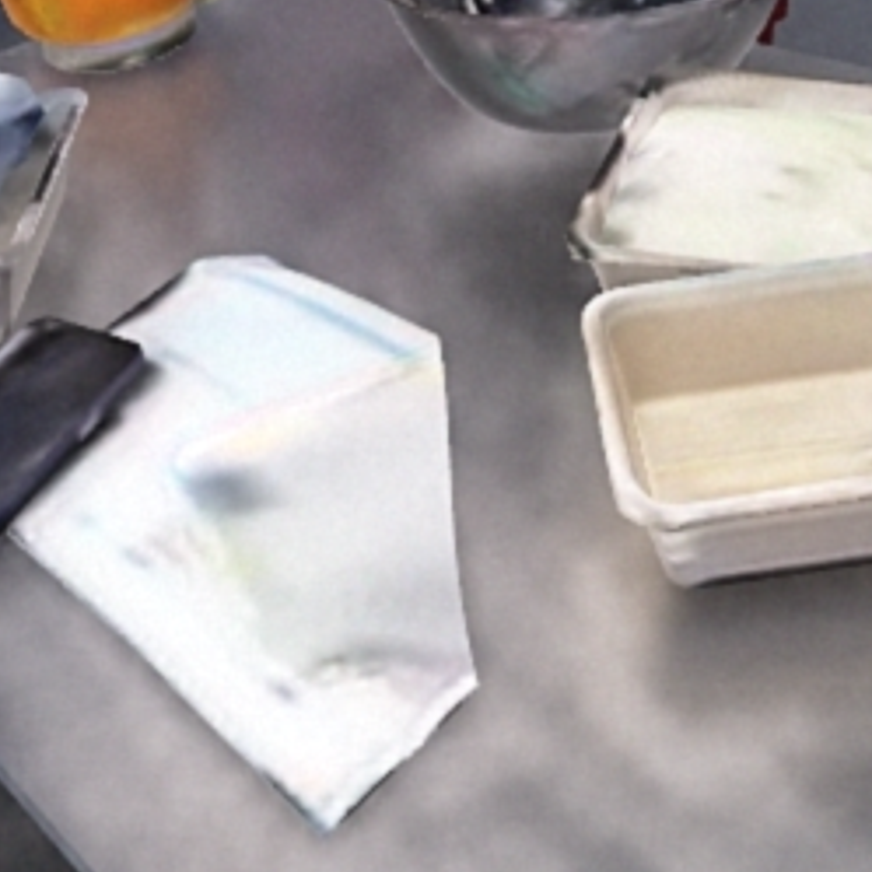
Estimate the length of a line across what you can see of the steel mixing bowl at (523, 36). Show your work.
Physical span ≈ 19.3 cm
Opposite edges: (395, 15), (770, 15)
Span in the image = 770 - 395 = 375 px
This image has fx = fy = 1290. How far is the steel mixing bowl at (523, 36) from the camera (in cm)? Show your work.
Distance from the camera = focal length * physical span / span in the image = 1290 * 19.3 / 375 = 66.4 cm
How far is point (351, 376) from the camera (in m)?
0.553
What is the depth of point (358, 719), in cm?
40.1
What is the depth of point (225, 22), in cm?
94.7
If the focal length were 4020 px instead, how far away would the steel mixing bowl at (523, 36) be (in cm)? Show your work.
Distance from the camera = focal length * physical span / span in the image = 4020 * 19.3 / 375 = 206.9 cm
